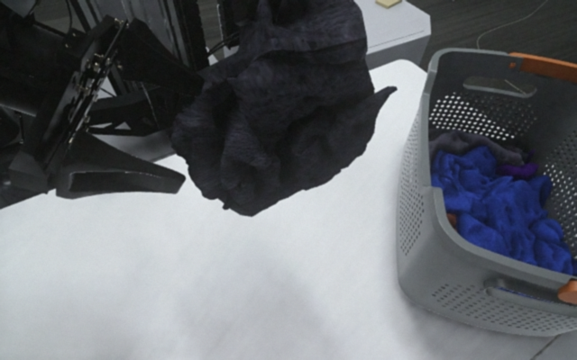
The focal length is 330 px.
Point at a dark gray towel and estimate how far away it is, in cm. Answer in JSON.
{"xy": [243, 147], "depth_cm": 22.7}
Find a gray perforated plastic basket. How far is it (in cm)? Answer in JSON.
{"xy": [425, 253], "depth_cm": 38.5}
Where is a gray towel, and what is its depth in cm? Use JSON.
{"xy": [517, 157], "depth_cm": 58.5}
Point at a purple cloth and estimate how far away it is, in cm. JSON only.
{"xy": [521, 175], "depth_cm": 56.5}
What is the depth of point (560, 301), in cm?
32.3
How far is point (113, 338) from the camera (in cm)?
43.9
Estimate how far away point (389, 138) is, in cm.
67.2
